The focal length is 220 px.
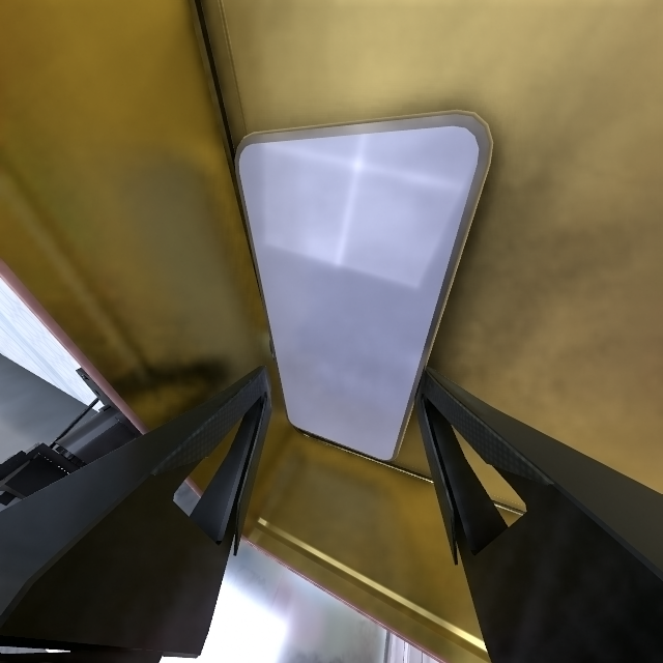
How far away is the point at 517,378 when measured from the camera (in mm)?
84

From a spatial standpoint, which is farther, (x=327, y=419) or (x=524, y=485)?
(x=327, y=419)

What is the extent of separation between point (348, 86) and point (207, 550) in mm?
135

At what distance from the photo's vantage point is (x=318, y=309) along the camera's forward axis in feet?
0.295

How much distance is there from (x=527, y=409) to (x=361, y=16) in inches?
5.38

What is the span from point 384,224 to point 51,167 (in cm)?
7.6

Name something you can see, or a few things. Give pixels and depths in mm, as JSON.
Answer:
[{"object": "phone", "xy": [411, 199], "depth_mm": 59}]

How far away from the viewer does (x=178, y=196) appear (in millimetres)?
67

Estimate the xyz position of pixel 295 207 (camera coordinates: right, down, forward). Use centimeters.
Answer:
(-1.2, -4.1, 7.2)

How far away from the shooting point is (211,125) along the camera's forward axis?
0.241 feet

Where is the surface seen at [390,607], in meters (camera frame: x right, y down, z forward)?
(0.027, 0.129, 0.101)

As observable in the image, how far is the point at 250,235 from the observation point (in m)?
0.084

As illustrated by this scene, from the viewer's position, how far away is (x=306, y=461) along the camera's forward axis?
157 mm

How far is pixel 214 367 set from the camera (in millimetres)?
91

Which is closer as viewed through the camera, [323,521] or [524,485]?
[524,485]

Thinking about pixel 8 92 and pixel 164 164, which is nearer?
pixel 8 92

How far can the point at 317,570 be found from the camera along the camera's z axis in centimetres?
11.2

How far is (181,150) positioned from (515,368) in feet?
0.447
